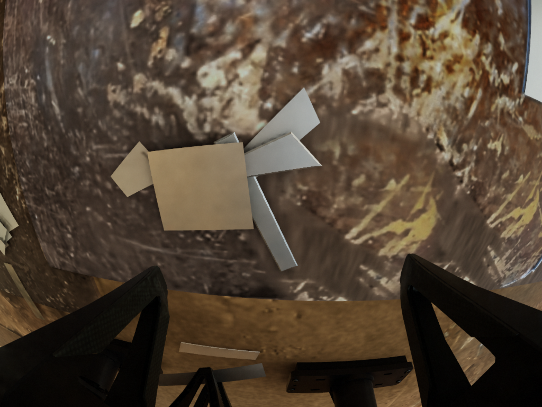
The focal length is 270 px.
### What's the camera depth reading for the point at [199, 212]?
21.5 centimetres

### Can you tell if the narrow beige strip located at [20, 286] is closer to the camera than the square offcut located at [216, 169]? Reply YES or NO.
NO

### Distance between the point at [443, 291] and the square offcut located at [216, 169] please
16.4 centimetres

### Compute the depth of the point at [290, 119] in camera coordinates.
18.2 centimetres

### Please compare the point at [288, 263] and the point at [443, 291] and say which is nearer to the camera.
the point at [443, 291]

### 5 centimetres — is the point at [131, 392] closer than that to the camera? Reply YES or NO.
NO

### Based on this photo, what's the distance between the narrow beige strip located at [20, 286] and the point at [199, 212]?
37.5 centimetres

